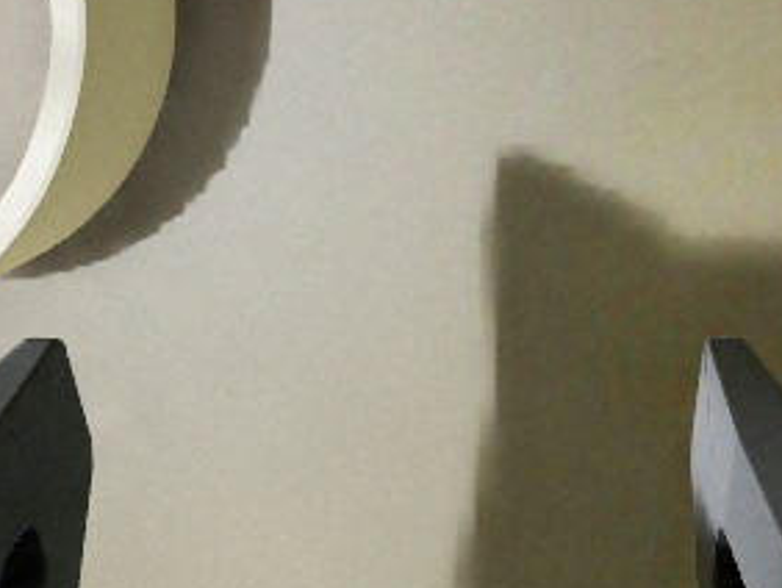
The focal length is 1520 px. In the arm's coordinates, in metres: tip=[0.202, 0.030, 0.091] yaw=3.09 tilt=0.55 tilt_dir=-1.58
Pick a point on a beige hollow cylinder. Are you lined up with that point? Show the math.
Beige hollow cylinder: at (103, 37)
Going straight down, the gripper lands at: (456, 206)
Error right in the image ≈ -0.041 m
Error up in the image ≈ 0.026 m
Image right, in the arm's axes = (cos(yaw), sin(yaw)) = (cos(3.09), sin(3.09)) = (-0.999, 0.052)
Image up, in the arm's axes = (-sin(yaw), cos(yaw)) = (-0.052, -0.999)
Move = error right × image right + error up × image up = -0.041 × (-0.999, 0.052) + 0.026 × (-0.052, -0.999) = (0.040, -0.028) m
Goal = tip + move = (0.202, 0.030) + (0.040, -0.028) = (0.242, 0.002) m
Length of the move = √(0.040² + (-0.028)²) = 0.049 m
Lined up (within 0.02 m)? 0.049 ≥ 0.02, so no
